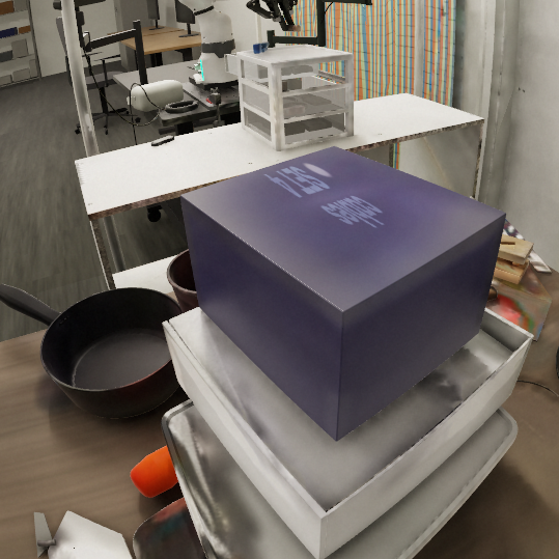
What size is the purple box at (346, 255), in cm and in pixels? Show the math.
Physical size ≈ 20.0 cm
Opposite edges: (260, 169), (449, 357)
Apparent size = √((449 − 260)² + (357 − 169)²) = 267 px
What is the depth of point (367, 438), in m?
0.285
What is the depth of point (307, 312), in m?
0.242
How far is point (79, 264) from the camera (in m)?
2.127
